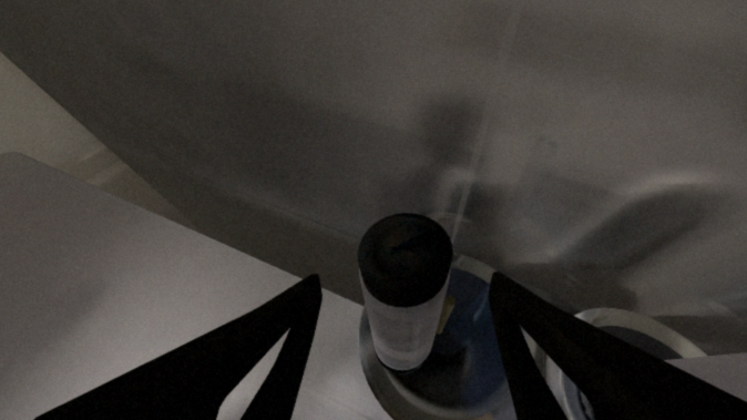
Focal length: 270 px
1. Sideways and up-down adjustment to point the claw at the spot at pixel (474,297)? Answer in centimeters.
right by 5.7, then down by 8.4
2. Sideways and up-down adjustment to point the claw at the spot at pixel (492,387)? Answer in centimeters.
right by 5.9, then down by 11.0
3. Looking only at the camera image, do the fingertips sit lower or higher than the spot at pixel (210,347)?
higher
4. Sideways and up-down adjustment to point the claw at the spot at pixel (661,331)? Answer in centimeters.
right by 20.0, then down by 9.8
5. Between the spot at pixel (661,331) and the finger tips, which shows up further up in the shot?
the finger tips
